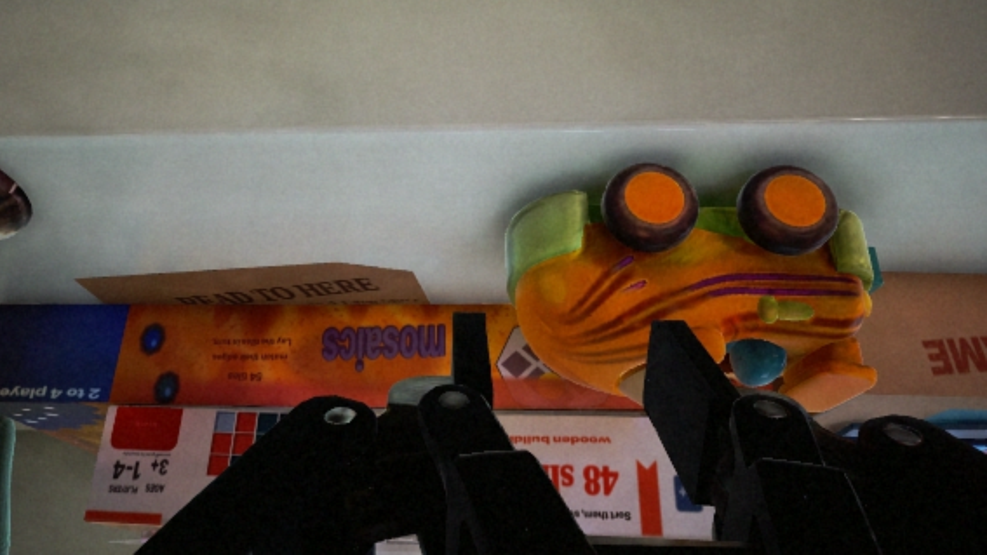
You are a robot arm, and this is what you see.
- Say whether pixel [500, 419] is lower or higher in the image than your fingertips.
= lower
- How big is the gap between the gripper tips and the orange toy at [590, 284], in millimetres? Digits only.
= 69
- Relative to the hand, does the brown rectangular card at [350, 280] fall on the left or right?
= left
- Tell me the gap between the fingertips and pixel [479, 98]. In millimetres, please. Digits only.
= 96
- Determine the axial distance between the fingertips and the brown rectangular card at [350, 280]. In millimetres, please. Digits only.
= 162
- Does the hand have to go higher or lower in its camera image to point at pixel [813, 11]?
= up
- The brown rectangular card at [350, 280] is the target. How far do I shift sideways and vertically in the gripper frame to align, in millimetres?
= left by 68; down by 44
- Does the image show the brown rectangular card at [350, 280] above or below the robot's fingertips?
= above
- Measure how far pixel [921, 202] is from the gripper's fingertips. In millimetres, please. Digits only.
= 171
